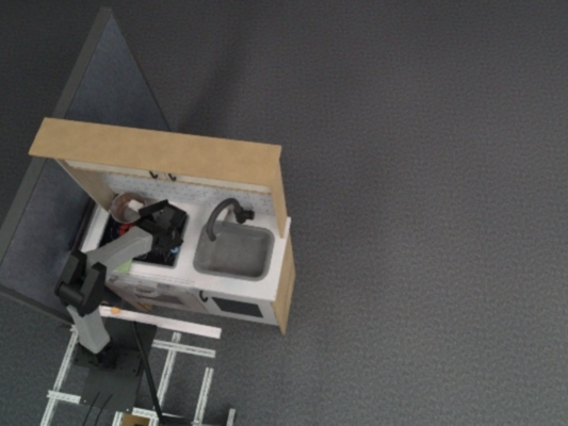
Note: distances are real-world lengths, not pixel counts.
The estimated distance from pixel (289,169) to pixel (390,218) is 0.55 m.
Between pixel (390,218) and pixel (10,241), the one that comes first in depth is pixel (10,241).
Along the camera's viewing axis, pixel (231,12) is 2.89 m out.
The real-world distance between pixel (231,12) and pixel (507,406) is approximately 2.50 m.
Relative to pixel (534,366), pixel (289,169) is further back by 0.45 m.
The depth of pixel (507,406) is 1.91 m.
Pixel (554,173) has a depth from the camera of 2.31 m.
